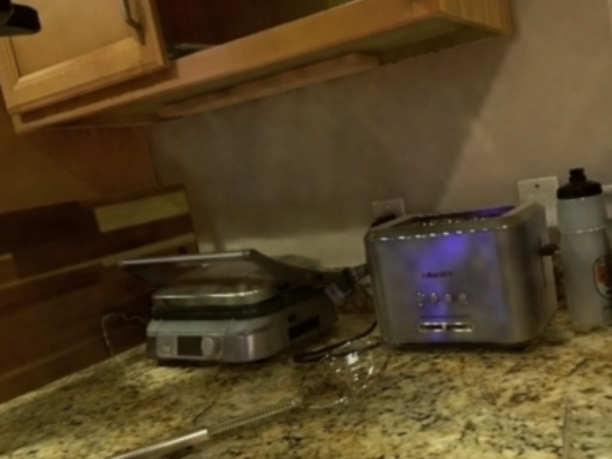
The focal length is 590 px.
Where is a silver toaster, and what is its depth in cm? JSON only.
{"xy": [509, 261], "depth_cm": 82.4}
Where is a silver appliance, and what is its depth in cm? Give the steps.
Location: (223, 303)
Edges: (153, 302), (337, 310)
Apparent size = √((337 - 153)² + (310 - 302)²) = 184 px
Real size ≈ 33.9 cm
Distance from the camera = focal length × real size / apparent size = 590 × 33.9 / 184 = 108.7 cm
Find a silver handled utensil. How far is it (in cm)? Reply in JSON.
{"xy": [195, 435], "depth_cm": 72.8}
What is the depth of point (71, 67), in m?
1.010
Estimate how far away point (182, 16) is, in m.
1.279
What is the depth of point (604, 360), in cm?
78.3
